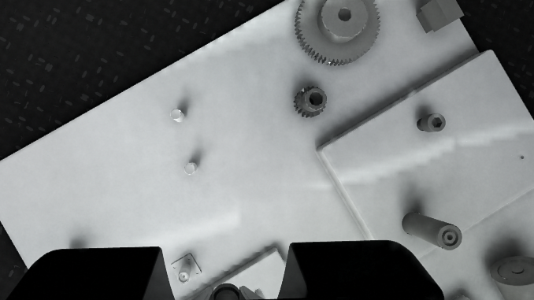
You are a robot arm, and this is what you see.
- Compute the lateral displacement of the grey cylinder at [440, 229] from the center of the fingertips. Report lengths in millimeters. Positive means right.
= 132
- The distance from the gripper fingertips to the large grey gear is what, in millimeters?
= 201
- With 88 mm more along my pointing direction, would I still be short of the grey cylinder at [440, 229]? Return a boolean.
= False
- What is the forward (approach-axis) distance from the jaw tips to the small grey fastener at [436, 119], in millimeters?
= 87
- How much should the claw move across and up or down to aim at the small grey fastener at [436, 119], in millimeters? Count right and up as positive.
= [149, 60]
